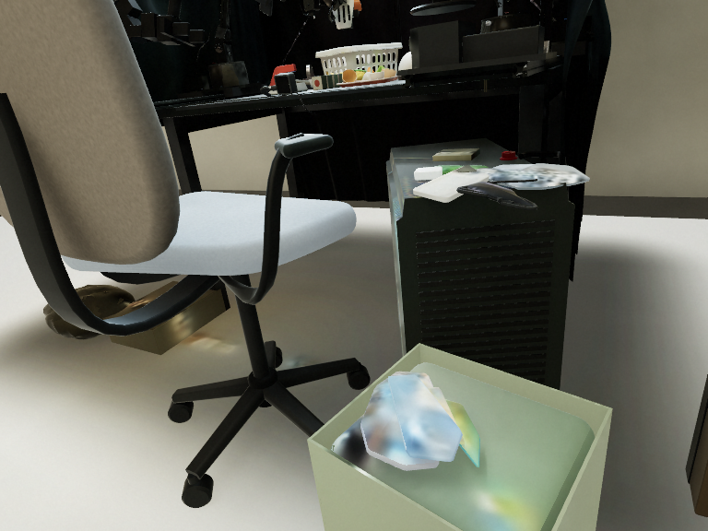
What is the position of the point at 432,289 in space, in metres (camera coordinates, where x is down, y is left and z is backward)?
(0.040, -0.135, -0.771)

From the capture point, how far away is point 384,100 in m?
1.76

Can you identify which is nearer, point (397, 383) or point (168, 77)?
point (397, 383)

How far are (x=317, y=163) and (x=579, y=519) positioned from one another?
1784 millimetres

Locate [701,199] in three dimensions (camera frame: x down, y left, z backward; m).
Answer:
(-0.302, -1.592, -2.068)

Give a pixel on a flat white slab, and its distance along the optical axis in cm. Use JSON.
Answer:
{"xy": [447, 182], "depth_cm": 72.9}

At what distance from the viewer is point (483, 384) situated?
678 mm

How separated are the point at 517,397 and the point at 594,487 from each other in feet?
0.46

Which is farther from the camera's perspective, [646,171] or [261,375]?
[646,171]

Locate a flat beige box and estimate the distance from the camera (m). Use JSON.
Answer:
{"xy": [465, 155], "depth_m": 0.927}

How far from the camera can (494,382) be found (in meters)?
0.70

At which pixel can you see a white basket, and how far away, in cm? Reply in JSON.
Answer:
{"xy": [364, 50], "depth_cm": 147.4}

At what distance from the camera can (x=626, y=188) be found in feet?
7.21

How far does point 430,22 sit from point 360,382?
127.7 centimetres

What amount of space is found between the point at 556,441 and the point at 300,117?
1.78 m

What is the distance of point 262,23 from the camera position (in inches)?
75.17

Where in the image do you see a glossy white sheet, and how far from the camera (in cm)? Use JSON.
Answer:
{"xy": [553, 172], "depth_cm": 72.9}

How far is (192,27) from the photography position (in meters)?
1.66

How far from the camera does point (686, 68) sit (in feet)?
6.30

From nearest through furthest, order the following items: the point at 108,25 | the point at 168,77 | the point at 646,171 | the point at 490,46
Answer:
the point at 108,25 < the point at 490,46 < the point at 168,77 < the point at 646,171

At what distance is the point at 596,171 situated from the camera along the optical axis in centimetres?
222.8
